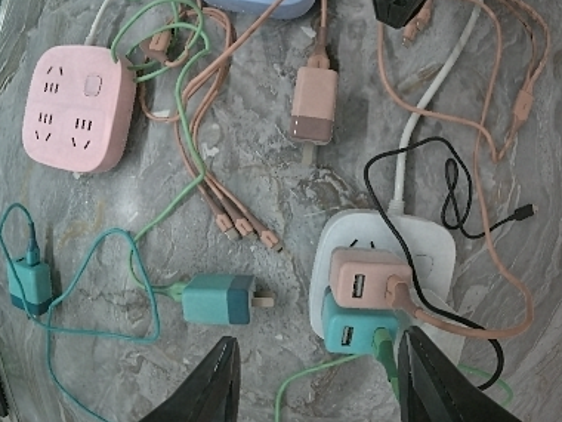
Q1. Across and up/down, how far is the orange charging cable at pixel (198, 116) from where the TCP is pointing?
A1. 8.2 cm left, 2.6 cm up

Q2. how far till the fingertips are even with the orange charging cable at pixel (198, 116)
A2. ~17.8 cm

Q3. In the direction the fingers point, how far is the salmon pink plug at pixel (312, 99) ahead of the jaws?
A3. ~14.4 cm

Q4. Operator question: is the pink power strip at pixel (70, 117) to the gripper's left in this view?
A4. yes

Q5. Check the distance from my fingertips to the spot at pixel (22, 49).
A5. ~36.5 cm

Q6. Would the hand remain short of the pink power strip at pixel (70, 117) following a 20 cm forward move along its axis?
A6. no

